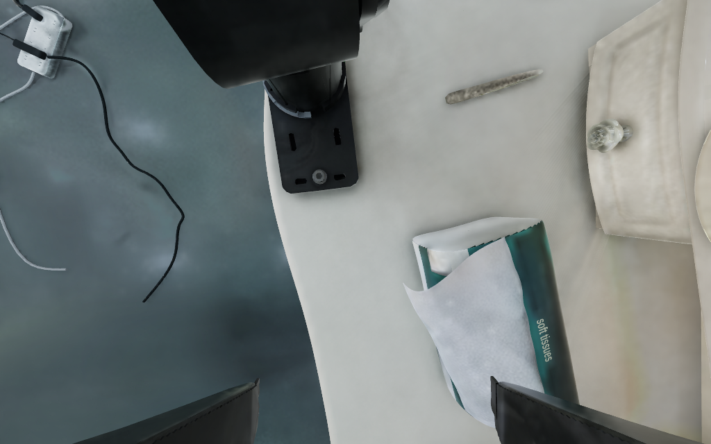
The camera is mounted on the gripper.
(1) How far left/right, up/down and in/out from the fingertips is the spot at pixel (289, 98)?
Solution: Left by 0.057m; up by 0.158m; forward by 0.101m
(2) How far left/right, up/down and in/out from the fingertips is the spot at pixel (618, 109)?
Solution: Right by 0.206m; up by 0.152m; forward by 0.107m
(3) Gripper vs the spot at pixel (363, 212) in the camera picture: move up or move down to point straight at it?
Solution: Up
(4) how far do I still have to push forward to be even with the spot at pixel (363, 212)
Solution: 0.153m
